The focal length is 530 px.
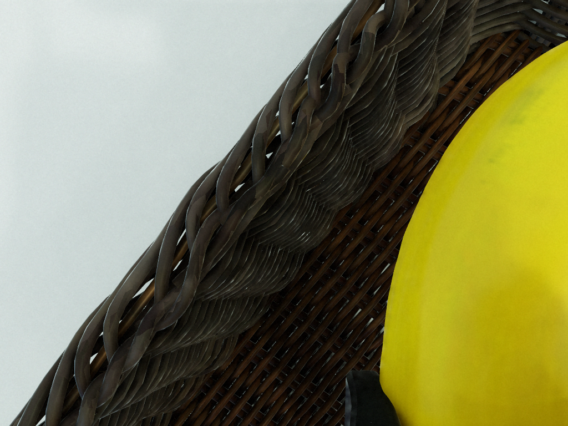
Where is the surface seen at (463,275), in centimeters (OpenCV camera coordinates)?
(3.0, 1.0, 8.9)

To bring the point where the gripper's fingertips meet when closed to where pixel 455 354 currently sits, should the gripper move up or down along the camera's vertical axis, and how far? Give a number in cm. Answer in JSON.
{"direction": "up", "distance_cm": 1.8}

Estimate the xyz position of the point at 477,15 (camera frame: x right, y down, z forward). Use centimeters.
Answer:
(6.8, -6.9, 18.7)

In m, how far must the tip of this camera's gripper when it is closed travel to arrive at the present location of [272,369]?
0.098

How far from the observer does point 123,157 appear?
0.747ft

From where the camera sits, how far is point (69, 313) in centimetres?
22.7

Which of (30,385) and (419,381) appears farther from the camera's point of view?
(30,385)

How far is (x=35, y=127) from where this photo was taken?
230 mm

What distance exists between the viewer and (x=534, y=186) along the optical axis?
0.089 m

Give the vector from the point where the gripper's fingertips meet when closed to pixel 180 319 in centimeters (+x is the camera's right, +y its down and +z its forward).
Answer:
(-6.4, -1.4, 1.5)

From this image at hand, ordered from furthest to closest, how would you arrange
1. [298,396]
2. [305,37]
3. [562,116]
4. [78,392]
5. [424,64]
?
[305,37] > [298,396] > [424,64] > [78,392] > [562,116]

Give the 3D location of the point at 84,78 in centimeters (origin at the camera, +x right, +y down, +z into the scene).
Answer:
(-8.6, -5.8, 23.0)

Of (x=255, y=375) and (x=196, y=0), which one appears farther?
(x=196, y=0)

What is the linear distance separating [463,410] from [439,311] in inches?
0.63

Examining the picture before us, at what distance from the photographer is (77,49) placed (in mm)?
231

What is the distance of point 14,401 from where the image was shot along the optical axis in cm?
22.7

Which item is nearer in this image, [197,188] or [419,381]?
[419,381]

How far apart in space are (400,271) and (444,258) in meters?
0.015

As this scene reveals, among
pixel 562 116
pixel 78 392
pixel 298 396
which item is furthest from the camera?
pixel 298 396

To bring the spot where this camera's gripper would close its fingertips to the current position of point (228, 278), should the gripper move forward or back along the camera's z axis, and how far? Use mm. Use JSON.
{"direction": "forward", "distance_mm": 24}

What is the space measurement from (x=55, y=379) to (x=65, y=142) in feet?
0.444

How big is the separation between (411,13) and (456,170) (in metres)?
0.053

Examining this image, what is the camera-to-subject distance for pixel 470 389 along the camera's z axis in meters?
0.086

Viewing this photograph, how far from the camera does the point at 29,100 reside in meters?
0.231

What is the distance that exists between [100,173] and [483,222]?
17.9 cm

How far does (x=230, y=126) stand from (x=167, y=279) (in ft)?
0.379

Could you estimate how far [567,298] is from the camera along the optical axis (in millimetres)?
86
